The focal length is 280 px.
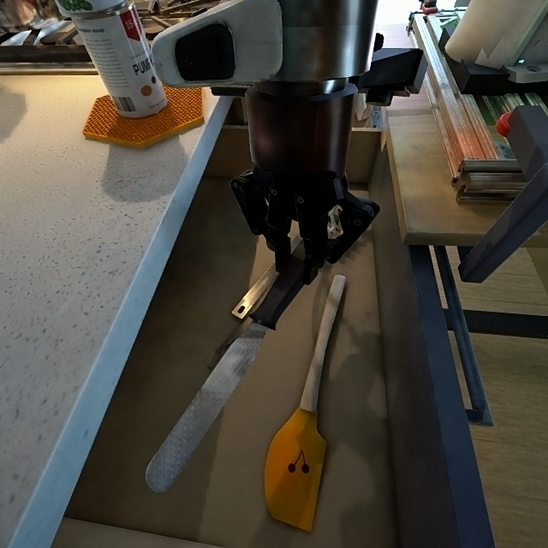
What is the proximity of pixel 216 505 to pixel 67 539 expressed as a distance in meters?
0.137

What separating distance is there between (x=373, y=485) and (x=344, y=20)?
0.409 meters

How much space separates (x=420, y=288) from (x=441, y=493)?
17.3 centimetres

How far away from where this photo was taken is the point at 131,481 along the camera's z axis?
0.330 m

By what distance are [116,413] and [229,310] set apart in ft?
0.658

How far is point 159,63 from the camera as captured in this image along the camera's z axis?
143 millimetres

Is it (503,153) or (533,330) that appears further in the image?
(533,330)

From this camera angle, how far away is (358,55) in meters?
0.152

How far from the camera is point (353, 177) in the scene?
59.1 centimetres

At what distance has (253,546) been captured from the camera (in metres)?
0.294

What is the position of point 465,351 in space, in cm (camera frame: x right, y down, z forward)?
(19.0, 7.7, 28.1)

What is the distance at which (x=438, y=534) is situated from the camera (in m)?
0.214

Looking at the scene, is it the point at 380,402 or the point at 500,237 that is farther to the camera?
the point at 380,402

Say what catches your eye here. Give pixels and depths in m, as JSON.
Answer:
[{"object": "dark handled utensil", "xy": [242, 346], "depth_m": 0.269}, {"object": "yellow spatula", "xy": [305, 449], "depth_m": 0.331}]

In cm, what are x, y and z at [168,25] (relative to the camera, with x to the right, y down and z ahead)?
(-18.9, -44.5, 50.7)

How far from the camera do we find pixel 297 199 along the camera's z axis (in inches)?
8.86

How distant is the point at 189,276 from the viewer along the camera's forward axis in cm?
48.7

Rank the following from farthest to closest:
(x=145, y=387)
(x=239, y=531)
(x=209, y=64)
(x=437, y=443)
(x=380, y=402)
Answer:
(x=145, y=387) > (x=380, y=402) > (x=239, y=531) > (x=437, y=443) > (x=209, y=64)
